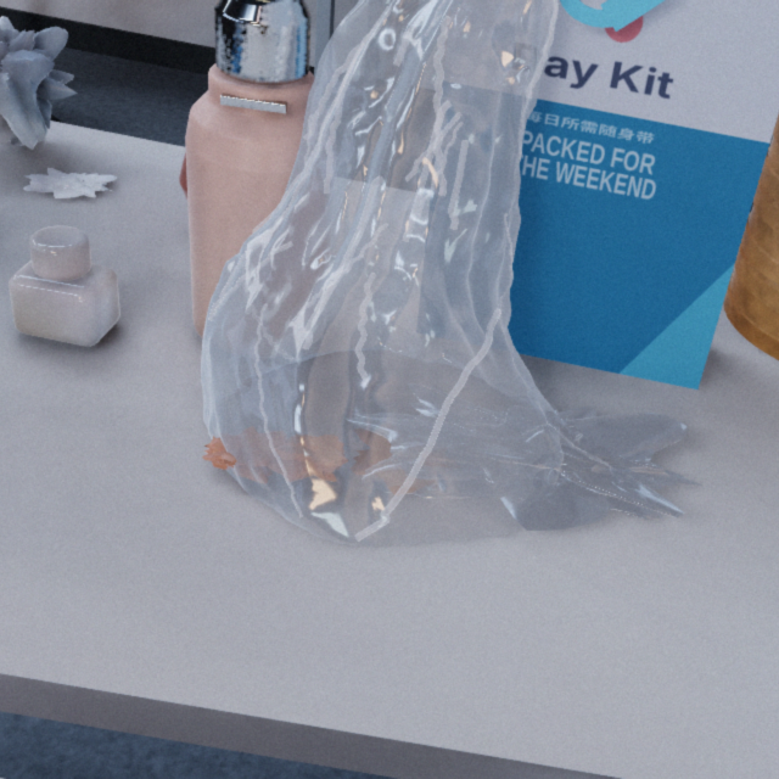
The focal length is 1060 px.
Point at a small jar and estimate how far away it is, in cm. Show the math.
Location: (68, 281)
Endpoints: (64, 226), (64, 342)
Size in the image = 342 - 226 = 116 px
True size ≈ 6.7 cm
Depth = focal length × true size / size in the image = 1060 × 6.7 / 116 = 61.2 cm
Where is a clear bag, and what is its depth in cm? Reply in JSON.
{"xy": [424, 136], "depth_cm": 52.4}
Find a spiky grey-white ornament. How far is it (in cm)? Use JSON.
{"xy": [10, 77], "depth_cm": 76.1}
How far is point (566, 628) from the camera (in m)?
0.496
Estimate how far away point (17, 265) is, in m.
0.689
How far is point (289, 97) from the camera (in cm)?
56.7
